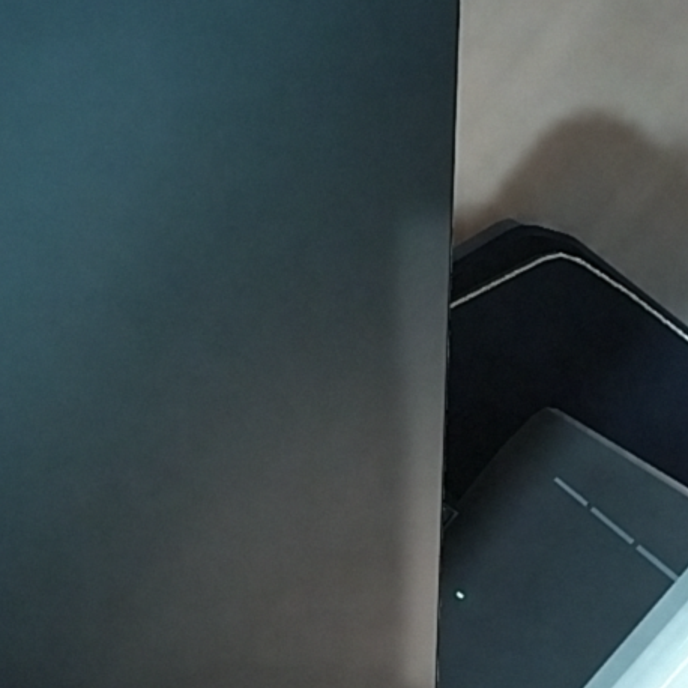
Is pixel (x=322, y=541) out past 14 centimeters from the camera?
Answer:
No.
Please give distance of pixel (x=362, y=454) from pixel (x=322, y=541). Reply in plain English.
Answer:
About 0.9 centimeters.
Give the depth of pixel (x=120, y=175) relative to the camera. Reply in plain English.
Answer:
10.2 centimeters.
